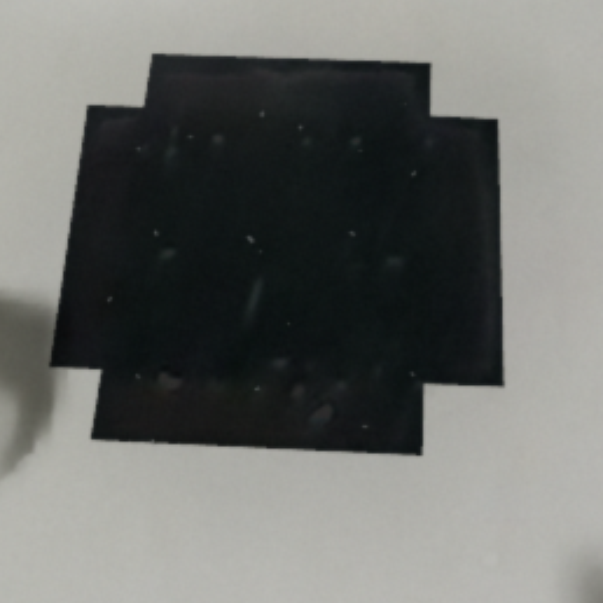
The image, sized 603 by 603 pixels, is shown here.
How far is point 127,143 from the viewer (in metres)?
0.429

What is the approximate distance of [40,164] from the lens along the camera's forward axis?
1.404 feet

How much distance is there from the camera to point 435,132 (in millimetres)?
425

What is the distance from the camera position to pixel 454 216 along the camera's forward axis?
41.1 cm

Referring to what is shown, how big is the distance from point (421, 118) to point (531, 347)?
0.093 metres

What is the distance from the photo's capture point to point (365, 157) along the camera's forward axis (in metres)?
0.422

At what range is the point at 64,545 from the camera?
37.4cm

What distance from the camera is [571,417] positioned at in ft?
1.250

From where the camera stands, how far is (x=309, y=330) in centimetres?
39.7

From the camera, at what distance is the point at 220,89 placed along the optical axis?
436mm

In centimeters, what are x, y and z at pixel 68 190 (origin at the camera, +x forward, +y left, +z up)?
(42.3, 8.1, 3.9)

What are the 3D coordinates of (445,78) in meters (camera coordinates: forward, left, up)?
(0.434, -0.053, 0.082)

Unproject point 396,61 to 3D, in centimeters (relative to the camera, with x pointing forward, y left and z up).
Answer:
(43.7, -3.5, 8.8)
